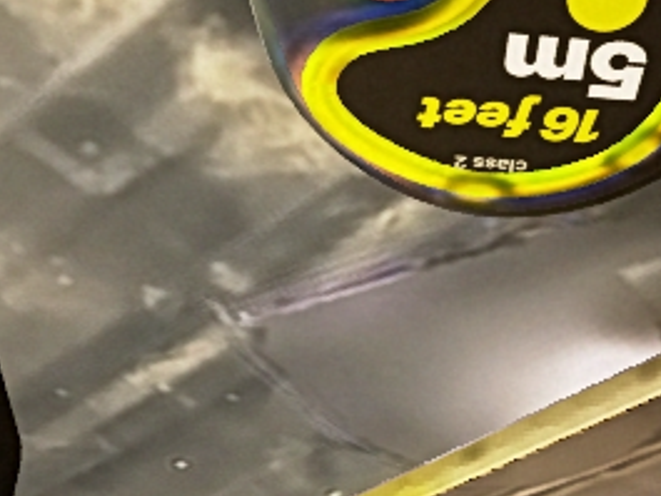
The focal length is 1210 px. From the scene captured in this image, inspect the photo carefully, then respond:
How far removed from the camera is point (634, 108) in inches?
6.65

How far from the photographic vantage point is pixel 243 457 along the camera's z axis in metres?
0.296

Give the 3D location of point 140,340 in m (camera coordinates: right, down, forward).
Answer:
(-0.042, 0.020, 0.269)

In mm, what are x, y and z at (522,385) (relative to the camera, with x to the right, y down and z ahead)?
(43, 31, 269)

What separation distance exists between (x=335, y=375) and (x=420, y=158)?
103mm

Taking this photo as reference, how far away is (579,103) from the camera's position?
169mm

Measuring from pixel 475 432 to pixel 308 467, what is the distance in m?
0.043

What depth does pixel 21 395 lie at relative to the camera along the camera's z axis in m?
0.286

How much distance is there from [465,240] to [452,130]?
68mm

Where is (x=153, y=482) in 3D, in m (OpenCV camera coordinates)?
(-0.044, 0.058, 0.306)

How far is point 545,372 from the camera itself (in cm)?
26.5

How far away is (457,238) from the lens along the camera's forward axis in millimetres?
239

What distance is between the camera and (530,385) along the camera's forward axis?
269 millimetres

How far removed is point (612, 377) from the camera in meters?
0.265

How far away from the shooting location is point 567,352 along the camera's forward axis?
26.0 cm
